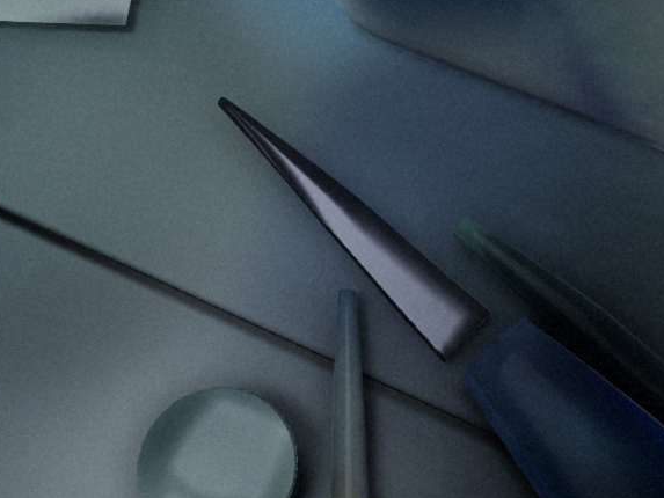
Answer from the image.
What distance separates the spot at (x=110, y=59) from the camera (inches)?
5.4 inches

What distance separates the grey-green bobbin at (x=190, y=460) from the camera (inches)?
4.0 inches

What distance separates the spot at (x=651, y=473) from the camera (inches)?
3.9 inches

